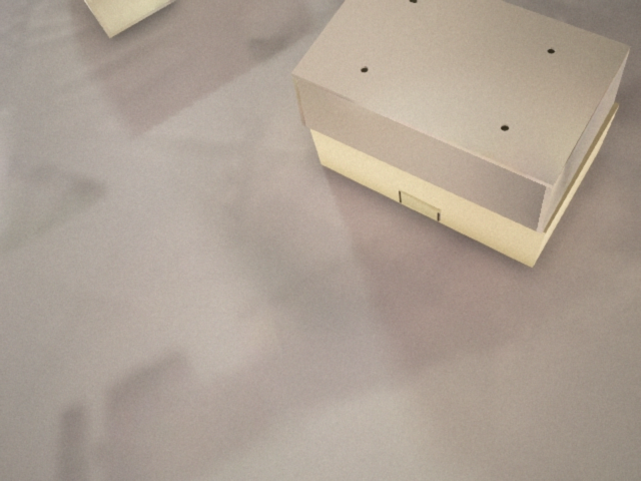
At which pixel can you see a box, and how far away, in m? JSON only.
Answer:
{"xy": [378, 94], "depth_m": 0.284}

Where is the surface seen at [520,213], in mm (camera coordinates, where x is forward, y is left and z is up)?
(286, -76, 10)

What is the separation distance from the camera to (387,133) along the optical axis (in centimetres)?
29.1

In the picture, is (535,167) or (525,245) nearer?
(535,167)

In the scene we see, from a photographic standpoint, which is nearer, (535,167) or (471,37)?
(535,167)

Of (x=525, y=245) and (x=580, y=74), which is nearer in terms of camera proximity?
(x=580, y=74)

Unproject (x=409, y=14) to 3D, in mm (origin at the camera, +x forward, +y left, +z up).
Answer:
(298, -35, 89)

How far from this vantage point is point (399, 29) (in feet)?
0.97

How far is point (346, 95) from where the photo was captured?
286mm

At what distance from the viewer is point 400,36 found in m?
0.29

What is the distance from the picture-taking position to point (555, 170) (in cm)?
26.0

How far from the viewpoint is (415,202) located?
333 mm

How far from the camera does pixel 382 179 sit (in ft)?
1.09

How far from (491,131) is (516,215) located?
0.04 m

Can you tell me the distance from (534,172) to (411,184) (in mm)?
69

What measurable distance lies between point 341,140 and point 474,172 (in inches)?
2.51

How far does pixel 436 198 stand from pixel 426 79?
0.183 ft

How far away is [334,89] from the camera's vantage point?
287mm
